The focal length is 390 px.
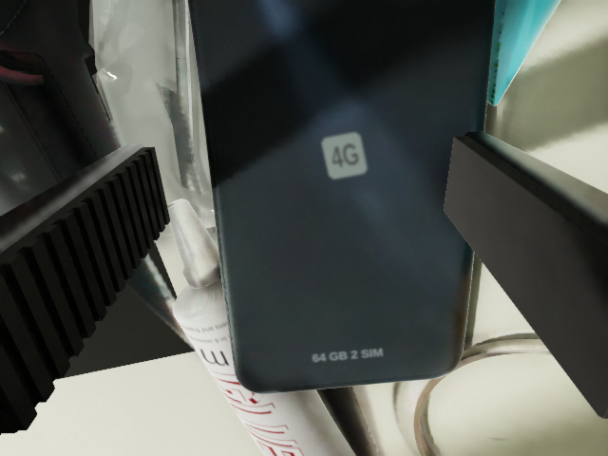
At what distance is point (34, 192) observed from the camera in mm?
167

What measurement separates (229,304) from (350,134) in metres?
0.06

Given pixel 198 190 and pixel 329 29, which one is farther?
pixel 198 190

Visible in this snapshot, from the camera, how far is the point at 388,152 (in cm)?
10.8

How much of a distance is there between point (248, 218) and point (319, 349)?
0.165 feet

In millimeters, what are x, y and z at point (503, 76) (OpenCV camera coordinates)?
(55, -42, 108)

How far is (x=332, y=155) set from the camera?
0.11 m

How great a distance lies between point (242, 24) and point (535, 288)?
85 mm

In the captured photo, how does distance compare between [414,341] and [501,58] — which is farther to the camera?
[414,341]

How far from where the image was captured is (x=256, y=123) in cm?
10.3

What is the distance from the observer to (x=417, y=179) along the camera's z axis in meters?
0.11

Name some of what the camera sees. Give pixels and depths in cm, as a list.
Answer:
- thin ring [470, 357]: 13.5 cm
- thin grey strip [180, 106]: 14.3 cm
- black pouch [16, 80]: 13.1 cm

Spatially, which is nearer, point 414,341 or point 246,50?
point 246,50

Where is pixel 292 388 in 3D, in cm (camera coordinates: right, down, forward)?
(-0.4, 5.4, 13.3)

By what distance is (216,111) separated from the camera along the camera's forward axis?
101 millimetres

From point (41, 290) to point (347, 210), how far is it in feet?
0.25

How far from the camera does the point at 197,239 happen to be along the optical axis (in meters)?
0.13

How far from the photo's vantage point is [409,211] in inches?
4.50
